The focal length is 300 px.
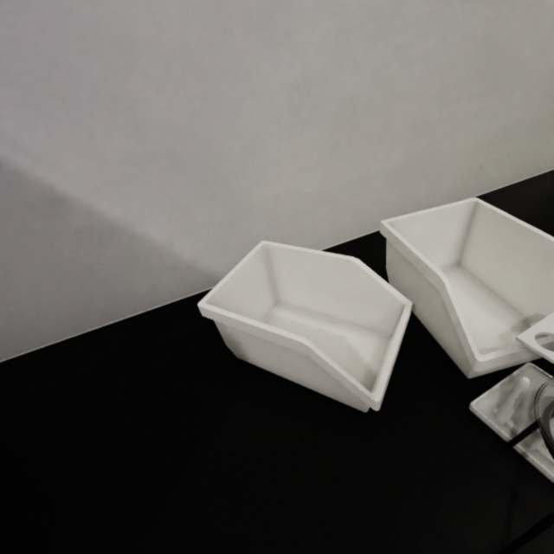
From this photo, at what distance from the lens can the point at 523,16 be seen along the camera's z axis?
491mm

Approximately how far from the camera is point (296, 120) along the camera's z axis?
0.458 meters

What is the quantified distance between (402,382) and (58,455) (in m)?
0.429

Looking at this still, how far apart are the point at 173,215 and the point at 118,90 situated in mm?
173

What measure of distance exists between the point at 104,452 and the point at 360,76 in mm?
623

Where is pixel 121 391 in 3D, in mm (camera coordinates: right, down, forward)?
(-220, 162, 421)

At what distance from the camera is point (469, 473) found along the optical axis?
0.936ft

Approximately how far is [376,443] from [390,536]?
0.249ft

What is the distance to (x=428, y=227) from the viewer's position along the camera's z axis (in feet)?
1.503

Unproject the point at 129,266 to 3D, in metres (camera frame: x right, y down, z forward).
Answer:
(-0.245, -0.018, 0.493)

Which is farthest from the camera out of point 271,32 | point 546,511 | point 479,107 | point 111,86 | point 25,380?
point 479,107

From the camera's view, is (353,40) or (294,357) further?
(353,40)

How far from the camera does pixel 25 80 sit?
0.334 m

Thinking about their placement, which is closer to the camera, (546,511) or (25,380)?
(546,511)

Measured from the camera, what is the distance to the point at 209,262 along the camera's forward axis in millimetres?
542

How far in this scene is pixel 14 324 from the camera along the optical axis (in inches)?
18.90

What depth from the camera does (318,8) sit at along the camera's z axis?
390 mm

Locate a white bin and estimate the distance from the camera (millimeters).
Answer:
(309, 330), 450 millimeters
